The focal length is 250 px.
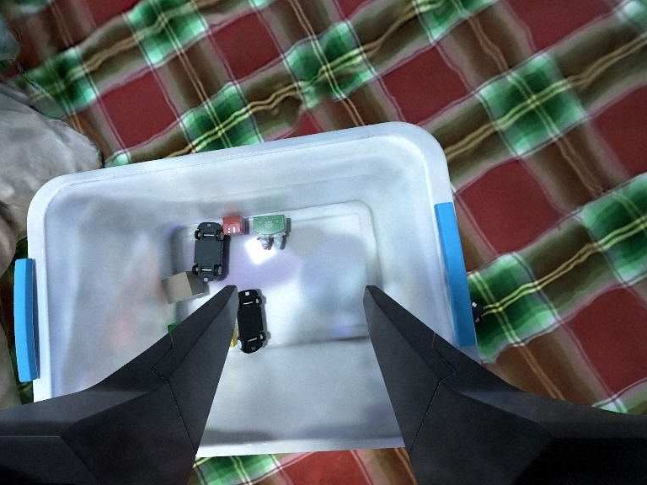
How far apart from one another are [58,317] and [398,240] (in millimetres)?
235

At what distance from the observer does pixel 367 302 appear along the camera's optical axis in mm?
108

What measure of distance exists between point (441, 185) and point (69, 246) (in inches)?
9.36

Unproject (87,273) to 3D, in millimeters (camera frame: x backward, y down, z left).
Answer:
(-162, 22, 171)

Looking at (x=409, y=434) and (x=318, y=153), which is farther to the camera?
(x=318, y=153)

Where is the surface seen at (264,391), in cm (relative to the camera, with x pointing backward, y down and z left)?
(-17.8, 10.8, 4.5)

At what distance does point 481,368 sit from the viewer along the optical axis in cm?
6.8

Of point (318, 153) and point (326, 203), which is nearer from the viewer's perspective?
point (318, 153)

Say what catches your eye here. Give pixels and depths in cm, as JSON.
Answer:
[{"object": "green toy", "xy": [262, 226], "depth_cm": 24.6}, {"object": "grey-beige block", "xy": [186, 287], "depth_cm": 23.1}, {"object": "upturned dark toy car", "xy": [214, 231], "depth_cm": 24.5}]

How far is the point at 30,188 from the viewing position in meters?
0.217

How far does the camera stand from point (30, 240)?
0.448ft

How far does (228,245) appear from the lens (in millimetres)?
261

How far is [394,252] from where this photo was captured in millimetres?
211

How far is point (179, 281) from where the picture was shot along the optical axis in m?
0.231

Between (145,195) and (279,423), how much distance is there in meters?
0.179

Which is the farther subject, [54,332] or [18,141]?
[18,141]

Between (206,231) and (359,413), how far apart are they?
205mm

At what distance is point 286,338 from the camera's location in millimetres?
259
